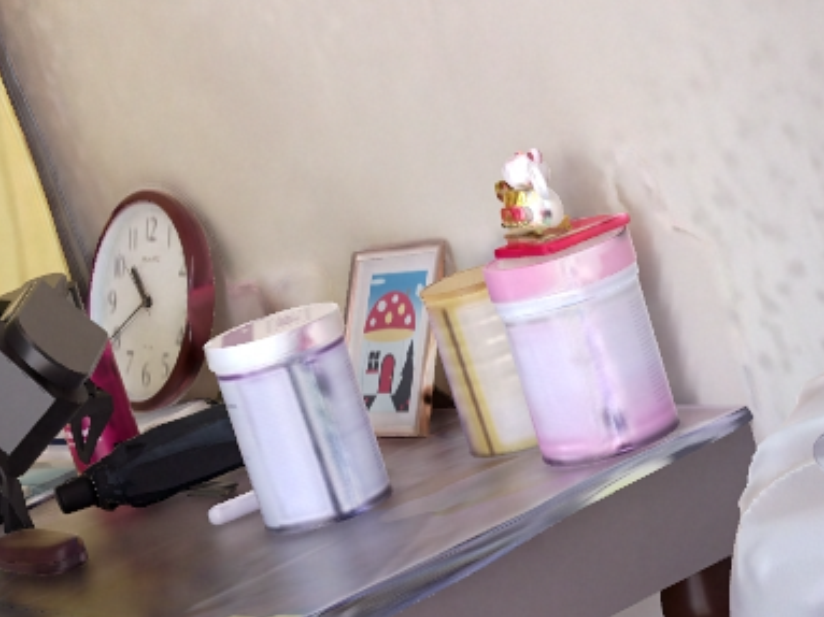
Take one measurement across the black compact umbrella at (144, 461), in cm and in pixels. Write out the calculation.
Physical size: about 7.5 cm
Edges: (135, 436), (159, 502)
Apparent size = sqrt((159 - 135)^2 + (502 - 436)^2) = 70 px
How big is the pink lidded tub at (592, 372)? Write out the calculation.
Physical size: about 15.4 cm
Edges: (567, 292), (618, 455)
Apparent size = sqrt((618 - 567)^2 + (455 - 292)^2) = 171 px
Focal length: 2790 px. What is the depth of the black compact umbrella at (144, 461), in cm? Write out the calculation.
Distance from the camera = focal length * physical size / apparent size = 2790 * 7.5 / 70 = 298.9 cm
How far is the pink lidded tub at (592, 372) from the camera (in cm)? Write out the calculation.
Distance from the camera = focal length * physical size / apparent size = 2790 * 15.4 / 171 = 251.3 cm
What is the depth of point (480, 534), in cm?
236.8
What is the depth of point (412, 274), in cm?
285.1
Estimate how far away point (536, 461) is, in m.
2.556
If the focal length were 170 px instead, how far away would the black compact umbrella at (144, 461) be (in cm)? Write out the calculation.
Distance from the camera = focal length * physical size / apparent size = 170 * 7.5 / 70 = 18.2 cm
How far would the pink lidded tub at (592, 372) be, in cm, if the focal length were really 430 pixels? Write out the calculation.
Distance from the camera = focal length * physical size / apparent size = 430 * 15.4 / 171 = 38.7 cm
